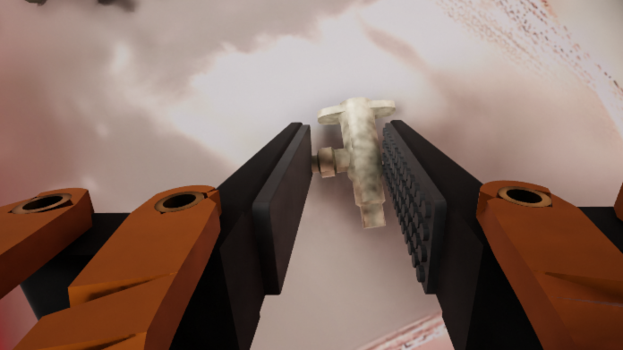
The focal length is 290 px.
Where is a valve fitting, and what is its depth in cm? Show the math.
Location: (370, 197)
Endpoints: (311, 158), (382, 164)
Size in pixels = sqrt((382 - 311)**2 + (164 - 158)**2) = 71 px
Physical size ~ 2.7 cm
Distance = focal length * physical size / size in pixels = 290 * 2.7 / 71 = 11.0 cm
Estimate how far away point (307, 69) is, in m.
0.142
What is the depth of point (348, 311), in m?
0.126
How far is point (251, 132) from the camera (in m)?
0.139
